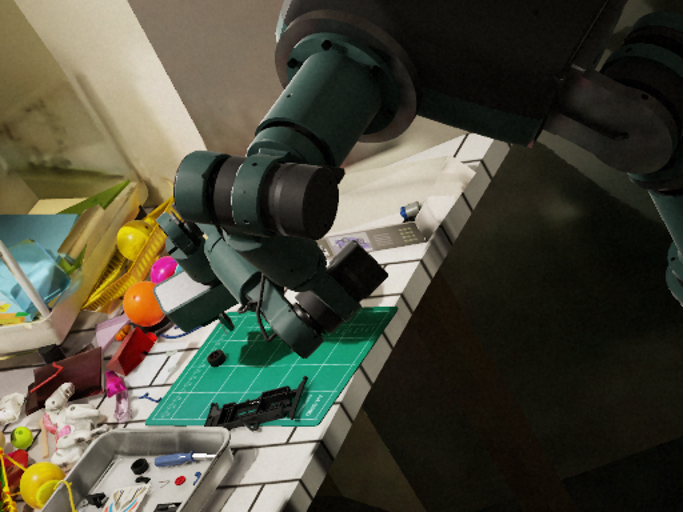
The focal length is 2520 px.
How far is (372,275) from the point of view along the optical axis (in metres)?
2.835

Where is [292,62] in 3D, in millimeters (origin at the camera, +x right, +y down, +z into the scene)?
(-52, -206, 2666)

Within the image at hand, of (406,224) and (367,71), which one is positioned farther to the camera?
(406,224)

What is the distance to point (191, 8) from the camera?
3.451 m

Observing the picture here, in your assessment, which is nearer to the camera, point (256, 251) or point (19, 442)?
point (256, 251)

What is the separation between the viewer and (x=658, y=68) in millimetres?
2713

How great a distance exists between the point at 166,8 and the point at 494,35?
89.7cm

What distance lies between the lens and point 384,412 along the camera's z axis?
3795 mm

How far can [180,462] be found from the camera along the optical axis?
3.176 m

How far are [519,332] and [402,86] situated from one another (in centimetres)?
112.2

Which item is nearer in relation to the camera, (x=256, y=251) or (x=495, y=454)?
(x=256, y=251)

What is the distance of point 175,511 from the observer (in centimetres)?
310.3

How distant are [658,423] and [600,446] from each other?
0.095m

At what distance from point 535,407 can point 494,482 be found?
15.6 cm

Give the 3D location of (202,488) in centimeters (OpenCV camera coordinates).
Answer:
(-17.0, 28.4, 307.5)

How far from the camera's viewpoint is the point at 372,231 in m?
3.357

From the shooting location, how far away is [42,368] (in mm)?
3518
